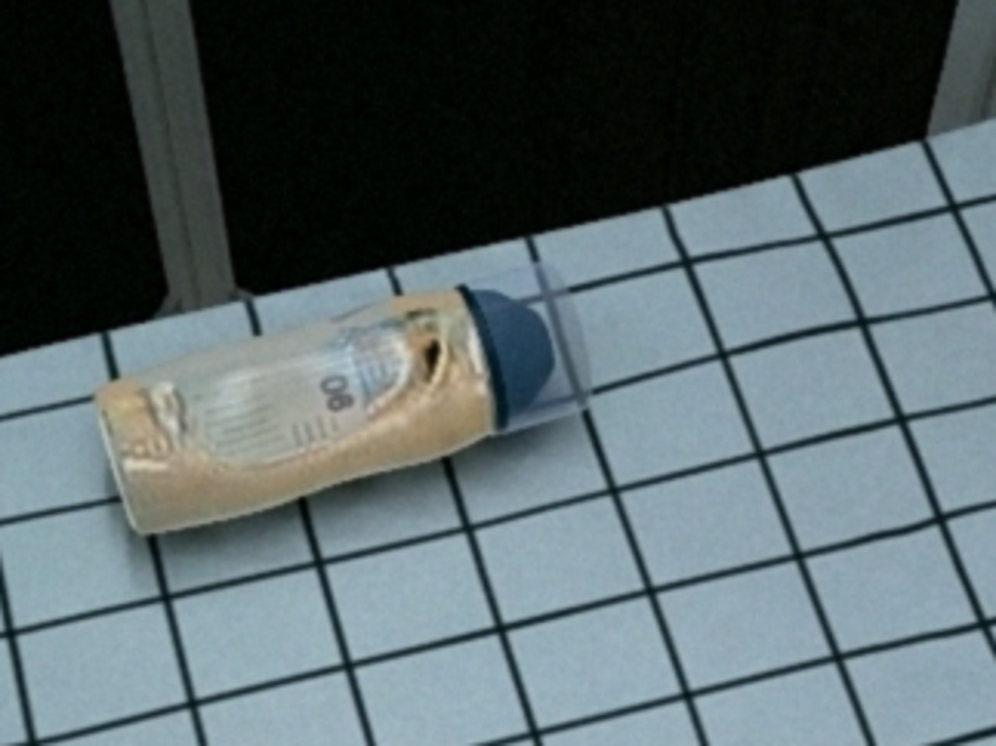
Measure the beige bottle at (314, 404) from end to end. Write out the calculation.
Physical span ~ 11.5 cm
Endpoints: (111, 465), (496, 351)
Span in pixels = sqrt((496 - 111)**2 + (465 - 351)**2) = 402 px
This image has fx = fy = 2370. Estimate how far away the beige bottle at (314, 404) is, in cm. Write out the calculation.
Distance from the camera = focal length * physical span / span in pixels = 2370 * 11.5 / 402 = 67.8 cm
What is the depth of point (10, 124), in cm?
123.8
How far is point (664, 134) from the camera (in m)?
1.128
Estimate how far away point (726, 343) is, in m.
0.749
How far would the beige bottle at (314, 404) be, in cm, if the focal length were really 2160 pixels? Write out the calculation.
Distance from the camera = focal length * physical span / span in pixels = 2160 * 11.5 / 402 = 61.8 cm
